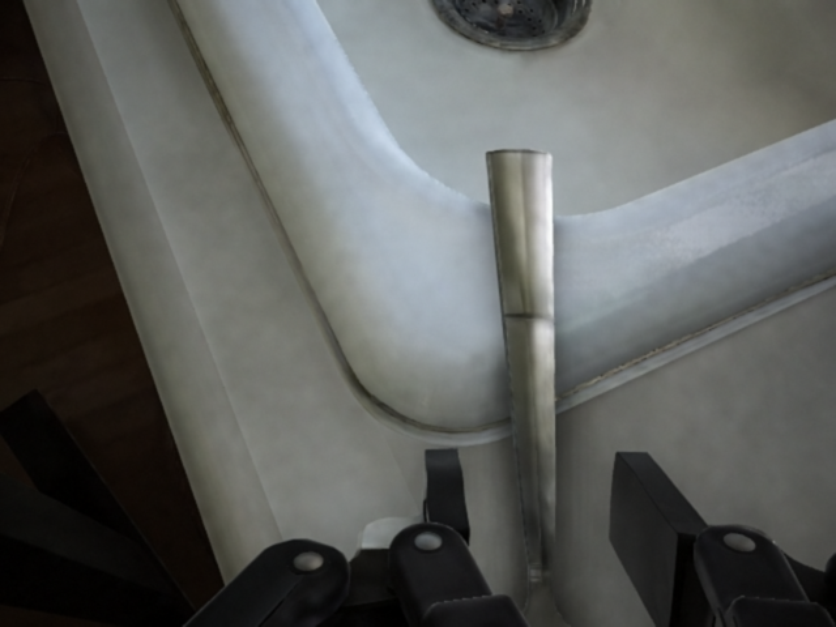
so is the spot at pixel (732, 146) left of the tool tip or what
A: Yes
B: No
B
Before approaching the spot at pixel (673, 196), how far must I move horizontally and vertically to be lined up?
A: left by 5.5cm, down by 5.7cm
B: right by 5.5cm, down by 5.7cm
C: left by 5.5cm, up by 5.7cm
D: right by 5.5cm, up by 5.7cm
D
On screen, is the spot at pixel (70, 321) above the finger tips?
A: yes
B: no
A
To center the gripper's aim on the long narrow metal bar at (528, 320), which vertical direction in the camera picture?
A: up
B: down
A
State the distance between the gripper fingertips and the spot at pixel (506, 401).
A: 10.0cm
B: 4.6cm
B
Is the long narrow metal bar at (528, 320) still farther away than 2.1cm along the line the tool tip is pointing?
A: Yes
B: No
A
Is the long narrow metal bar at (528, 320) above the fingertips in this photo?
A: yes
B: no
A
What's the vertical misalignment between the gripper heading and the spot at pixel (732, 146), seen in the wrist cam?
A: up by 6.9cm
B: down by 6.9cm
A
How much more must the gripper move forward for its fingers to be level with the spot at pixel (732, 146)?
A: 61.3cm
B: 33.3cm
B
